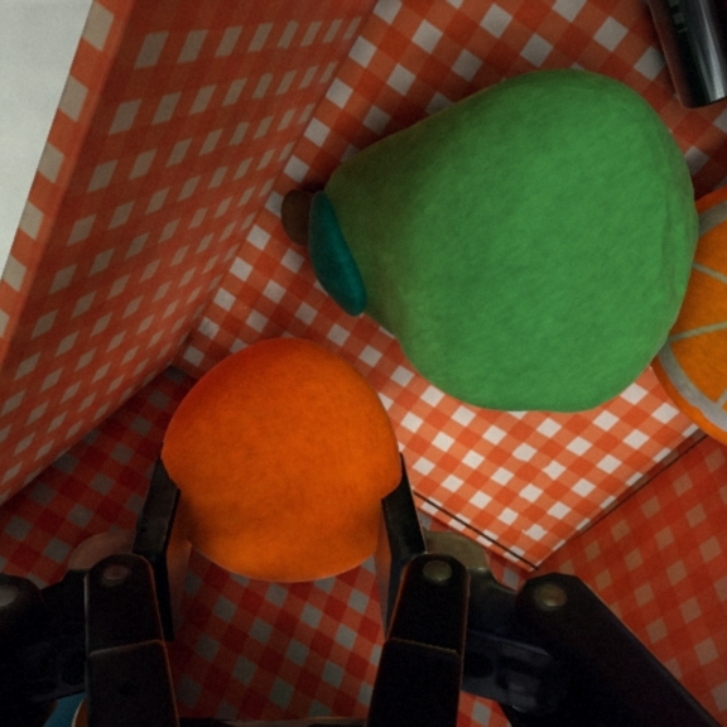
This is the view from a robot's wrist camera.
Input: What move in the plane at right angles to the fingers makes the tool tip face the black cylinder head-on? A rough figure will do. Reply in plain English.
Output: Move the gripper 0.08 metres to the right and 0.09 metres up.
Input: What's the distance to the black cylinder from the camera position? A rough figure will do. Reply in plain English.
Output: I'd say 0.15 metres.
